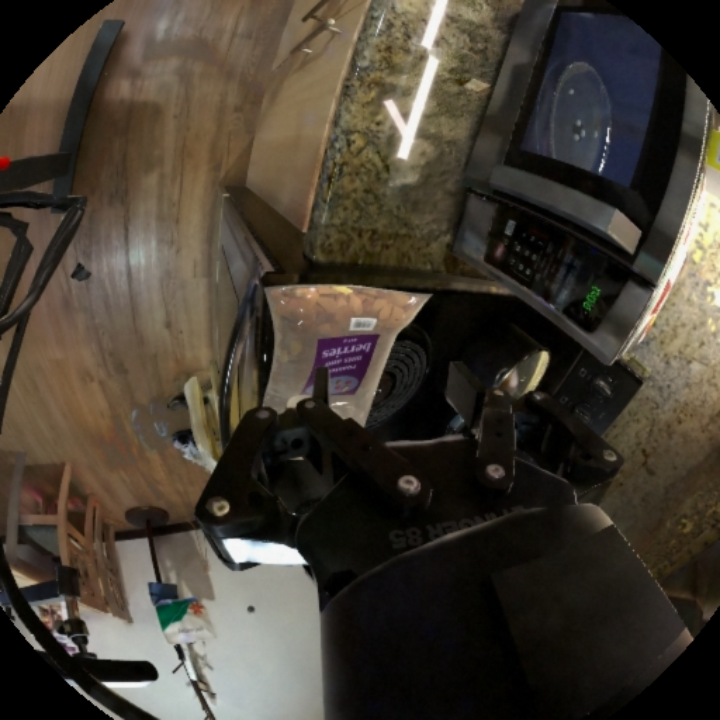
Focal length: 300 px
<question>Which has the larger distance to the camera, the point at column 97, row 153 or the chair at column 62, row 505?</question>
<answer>The more distant is the chair at column 62, row 505.</answer>
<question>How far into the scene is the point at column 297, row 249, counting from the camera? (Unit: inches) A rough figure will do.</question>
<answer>15 inches.</answer>
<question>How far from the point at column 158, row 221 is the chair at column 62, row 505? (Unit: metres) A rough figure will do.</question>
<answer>1.61 metres</answer>
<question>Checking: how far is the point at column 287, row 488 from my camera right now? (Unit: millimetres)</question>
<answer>That's 535 millimetres.</answer>
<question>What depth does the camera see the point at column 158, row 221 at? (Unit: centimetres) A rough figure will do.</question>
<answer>Depth: 83 centimetres.</answer>
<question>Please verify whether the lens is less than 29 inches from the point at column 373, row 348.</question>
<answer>yep</answer>
